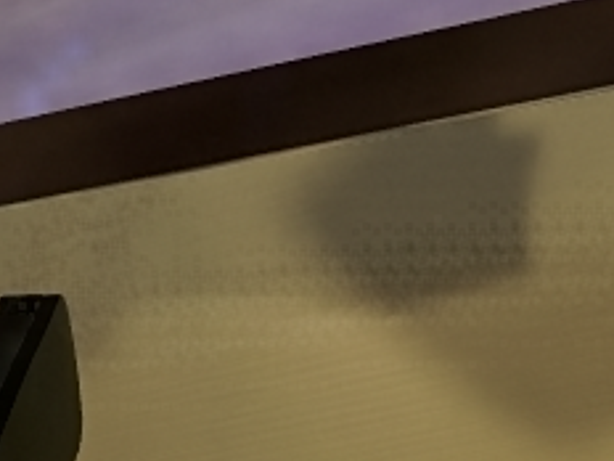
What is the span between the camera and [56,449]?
6.06 inches

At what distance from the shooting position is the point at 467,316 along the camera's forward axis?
0.24m

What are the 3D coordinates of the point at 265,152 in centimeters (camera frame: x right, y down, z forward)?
(-0.7, -1.4, 23.2)

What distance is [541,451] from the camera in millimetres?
257

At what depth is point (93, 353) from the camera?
0.867 feet

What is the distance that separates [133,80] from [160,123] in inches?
1.97

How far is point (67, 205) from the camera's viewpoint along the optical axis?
24.5 cm

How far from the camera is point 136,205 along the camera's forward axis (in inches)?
9.54

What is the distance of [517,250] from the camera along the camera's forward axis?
0.760 ft

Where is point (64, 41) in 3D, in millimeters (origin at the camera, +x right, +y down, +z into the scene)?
(-62, -49, 345)

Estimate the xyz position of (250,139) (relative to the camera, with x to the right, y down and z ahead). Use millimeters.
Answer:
(-10, -16, 239)

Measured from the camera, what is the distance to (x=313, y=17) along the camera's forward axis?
0.992ft

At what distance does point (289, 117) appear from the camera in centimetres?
24.1
